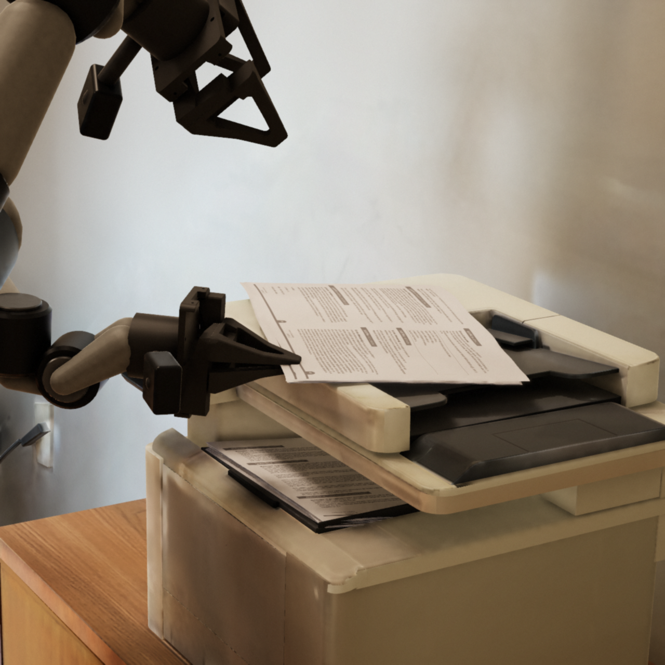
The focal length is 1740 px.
Identify the one closer to the camera: pixel (117, 534) or pixel (450, 492). Tell me briefly.
Pixel (450, 492), by the look of it.
Give me the range from the camera to pixel (506, 379). Tell me briefly.
Close to 1.49 m.
Of pixel (106, 555) and pixel (644, 424), which is a longer way from the camera? Answer in a sentence.
It's pixel (106, 555).
Depth to pixel (592, 434), please. Tell me briefly.
About 1.45 m from the camera.
what is distance between pixel (506, 379) and pixel (424, 596)
Tell me briefly.
approx 0.20 m
How far is pixel (117, 534) to pixel (644, 424)? Answer in a sentence.
It's about 0.70 m.
What's the camera's distance to pixel (424, 596)? Answer in a sentence.
Pixel (424, 596) sits about 1.44 m away.
How far is pixel (450, 492) from pixel (592, 434)? Tell me briefly.
Estimated: 0.16 m.
